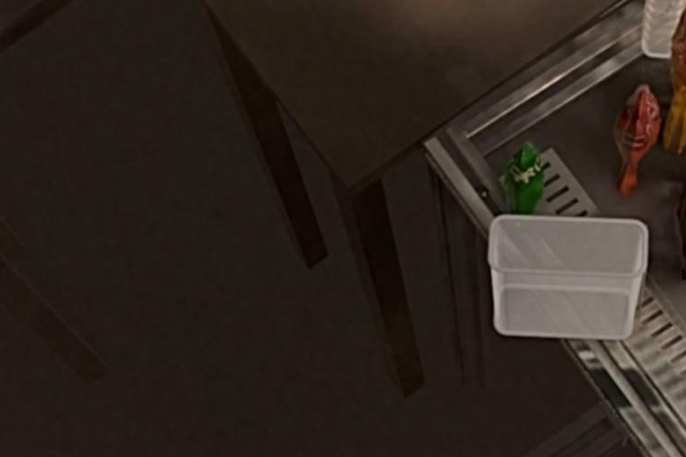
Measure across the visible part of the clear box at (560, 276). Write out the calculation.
Actual size ≈ 9.6 cm
Opposite edges: (491, 274), (645, 280)
Size in pixels = √((645 − 491)² + (280 − 274)²) = 154 px
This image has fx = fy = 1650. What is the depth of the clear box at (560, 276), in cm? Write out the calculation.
Depth = focal length × actual size ÷ size in pixels = 1650 × 9.6 ÷ 154 = 102.9 cm
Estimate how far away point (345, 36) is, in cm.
123.9
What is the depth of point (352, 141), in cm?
121.7
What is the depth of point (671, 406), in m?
1.149
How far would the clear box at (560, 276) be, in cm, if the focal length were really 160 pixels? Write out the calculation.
Depth = focal length × actual size ÷ size in pixels = 160 × 9.6 ÷ 154 = 10.0 cm
